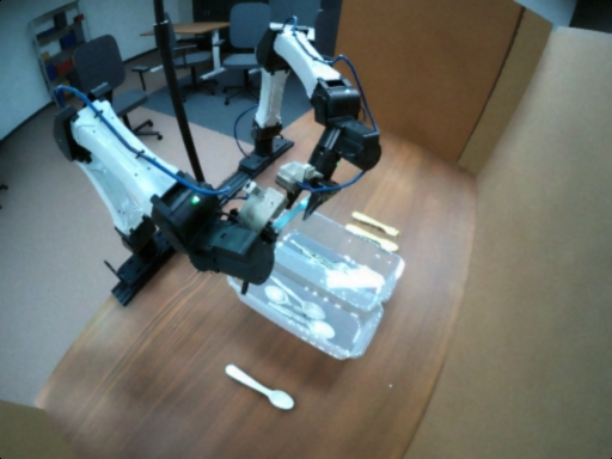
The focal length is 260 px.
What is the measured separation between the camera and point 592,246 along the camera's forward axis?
0.703ft

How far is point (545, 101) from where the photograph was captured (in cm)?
47.5

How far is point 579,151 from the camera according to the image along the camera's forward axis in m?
0.294

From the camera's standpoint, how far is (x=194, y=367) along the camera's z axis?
0.481 meters

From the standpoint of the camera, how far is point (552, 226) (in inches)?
13.40

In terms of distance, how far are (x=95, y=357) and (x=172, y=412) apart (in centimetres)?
24.6

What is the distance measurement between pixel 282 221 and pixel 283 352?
0.926 feet

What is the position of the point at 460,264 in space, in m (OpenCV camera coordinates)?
(0.476, 0.108, 0.707)

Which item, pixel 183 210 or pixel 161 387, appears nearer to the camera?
pixel 183 210

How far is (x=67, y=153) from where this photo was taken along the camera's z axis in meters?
0.276

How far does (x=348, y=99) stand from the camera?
42.3 cm

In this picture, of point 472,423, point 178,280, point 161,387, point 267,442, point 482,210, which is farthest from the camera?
point 482,210

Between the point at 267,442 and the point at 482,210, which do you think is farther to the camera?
the point at 482,210

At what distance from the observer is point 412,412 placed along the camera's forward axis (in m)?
0.452

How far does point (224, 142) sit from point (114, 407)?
7.068ft

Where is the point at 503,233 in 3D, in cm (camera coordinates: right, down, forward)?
(52.1, 1.1, 55.5)

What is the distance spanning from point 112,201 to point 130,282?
24.1cm
